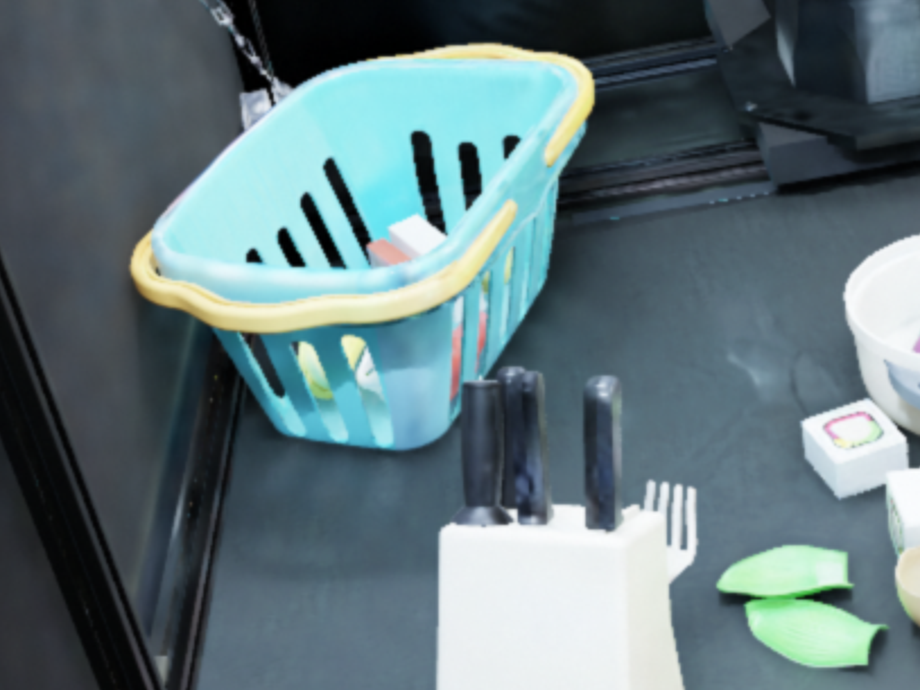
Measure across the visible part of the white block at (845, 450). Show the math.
Physical size ≈ 4.7 cm
Edges: (809, 463), (901, 432)
Apparent size = √((901 − 809)² + (463 − 432)²) = 97 px
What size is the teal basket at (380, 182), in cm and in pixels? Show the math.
Physical size ≈ 26.1 cm
Edges: (245, 379), (568, 56)
Apparent size = √((568 − 245)² + (379 − 56)²) = 457 px
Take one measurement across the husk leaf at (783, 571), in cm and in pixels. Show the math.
Physical size ≈ 5.7 cm
Edges: (719, 581), (847, 563)
Apparent size = √((847 − 719)² + (581 − 563)²) = 129 px
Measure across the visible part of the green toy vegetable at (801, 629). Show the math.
Physical size ≈ 5.7 cm
Edges: (746, 611), (867, 652)
Apparent size = √((867 − 746)² + (652 − 611)²) = 128 px
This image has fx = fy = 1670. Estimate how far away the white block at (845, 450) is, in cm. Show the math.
Distance = focal length × physical size / apparent size = 1670 × 4.7 / 97 = 80.9 cm
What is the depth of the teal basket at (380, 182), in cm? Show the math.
Distance = focal length × physical size / apparent size = 1670 × 26.1 / 457 = 95.4 cm
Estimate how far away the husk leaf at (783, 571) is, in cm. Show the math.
Distance = focal length × physical size / apparent size = 1670 × 5.7 / 129 = 73.8 cm
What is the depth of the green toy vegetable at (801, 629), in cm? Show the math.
Distance = focal length × physical size / apparent size = 1670 × 5.7 / 128 = 74.4 cm
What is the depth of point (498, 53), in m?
0.997
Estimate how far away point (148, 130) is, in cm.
94.6
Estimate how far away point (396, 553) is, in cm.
81.4
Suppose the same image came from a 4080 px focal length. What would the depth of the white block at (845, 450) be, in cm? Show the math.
Distance = focal length × physical size / apparent size = 4080 × 4.7 / 97 = 197.7 cm
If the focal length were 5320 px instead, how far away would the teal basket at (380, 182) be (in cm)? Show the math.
Distance = focal length × physical size / apparent size = 5320 × 26.1 / 457 = 303.8 cm
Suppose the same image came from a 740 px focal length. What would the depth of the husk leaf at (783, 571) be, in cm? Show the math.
Distance = focal length × physical size / apparent size = 740 × 5.7 / 129 = 32.7 cm
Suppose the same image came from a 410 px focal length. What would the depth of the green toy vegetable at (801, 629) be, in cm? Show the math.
Distance = focal length × physical size / apparent size = 410 × 5.7 / 128 = 18.3 cm
